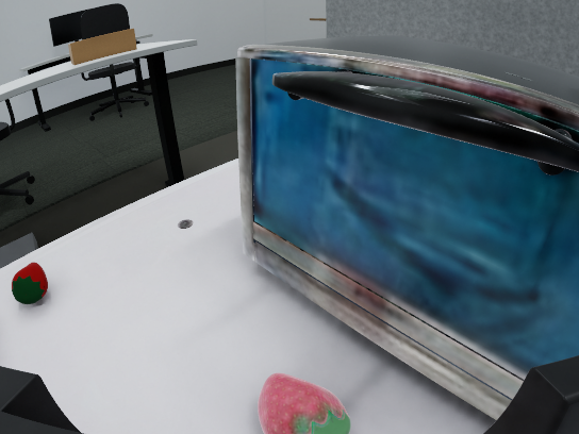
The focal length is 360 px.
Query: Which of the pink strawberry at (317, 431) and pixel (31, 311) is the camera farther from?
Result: Pixel (31, 311)
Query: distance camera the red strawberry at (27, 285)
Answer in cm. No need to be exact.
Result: 28 centimetres
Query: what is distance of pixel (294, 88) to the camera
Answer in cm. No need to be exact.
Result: 15 centimetres
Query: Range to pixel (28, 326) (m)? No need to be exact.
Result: 0.27 metres
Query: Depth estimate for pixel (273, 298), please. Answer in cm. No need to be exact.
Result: 31 centimetres
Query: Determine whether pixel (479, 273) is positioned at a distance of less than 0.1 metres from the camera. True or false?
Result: False
